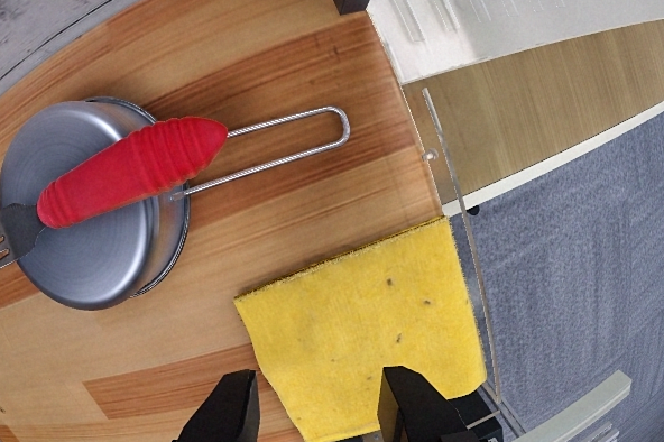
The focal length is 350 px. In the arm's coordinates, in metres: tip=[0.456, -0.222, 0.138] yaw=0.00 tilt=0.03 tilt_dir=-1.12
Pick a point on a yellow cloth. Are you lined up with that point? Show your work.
Yellow cloth: at (305, 340)
Where the gripper would land: (316, 334)
Offset right in the image ≈ -0.005 m
Offset up in the image ≈ -0.004 m
Image right, in the arm's axes = (cos(yaw), sin(yaw)) = (cos(0.00), sin(0.00)) = (1.000, 0.000)
Image up, in the arm's axes = (-sin(yaw), cos(yaw)) = (0.000, 1.000)
Move = offset right × image right + offset up × image up = -0.005 × (1.000, 0.000) + (-0.004) × (0.000, 1.000) = (-0.005, -0.004) m
Target = tip + move = (0.456, -0.222) + (-0.005, -0.004) = (0.451, -0.226) m
Length of the move = √((-0.005)² + (-0.004)²) = 0.006 m
Lined up (within 0.02 m)? 0.006 < 0.02, so yes
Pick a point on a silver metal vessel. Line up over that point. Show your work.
Silver metal vessel: at (70, 272)
Where the gripper would land: (316, 334)
Offset right in the image ≈ -0.104 m
Offset up in the image ≈ 0.034 m
Image right, in the arm's axes = (cos(yaw), sin(yaw)) = (cos(0.00), sin(0.00)) = (1.000, 0.000)
Image up, in the arm's axes = (-sin(yaw), cos(yaw)) = (0.000, 1.000)
Move = offset right × image right + offset up × image up = -0.104 × (1.000, 0.000) + 0.034 × (0.000, 1.000) = (-0.104, 0.034) m
Target = tip + move = (0.456, -0.222) + (-0.104, 0.034) = (0.352, -0.188) m
Length of the move = √((-0.104)² + 0.034²) = 0.109 m
Lined up before the move (within 0.02 m)? 0.109 ≥ 0.02, so no
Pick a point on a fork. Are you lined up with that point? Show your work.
Fork: at (168, 150)
Where the gripper would land: (316, 334)
Offset right in the image ≈ -0.050 m
Offset up in the image ≈ 0.082 m
Image right, in the arm's axes = (cos(yaw), sin(yaw)) = (cos(0.00), sin(0.00)) = (1.000, 0.000)
Image up, in the arm's axes = (-sin(yaw), cos(yaw)) = (0.000, 1.000)
Move = offset right × image right + offset up × image up = -0.050 × (1.000, 0.000) + 0.082 × (0.000, 1.000) = (-0.050, 0.082) m
Target = tip + move = (0.456, -0.222) + (-0.050, 0.082) = (0.406, -0.140) m
Length of the move = √((-0.050)² + 0.082²) = 0.096 m
Lined up (within 0.02 m)? 0.096 ≥ 0.02, so no
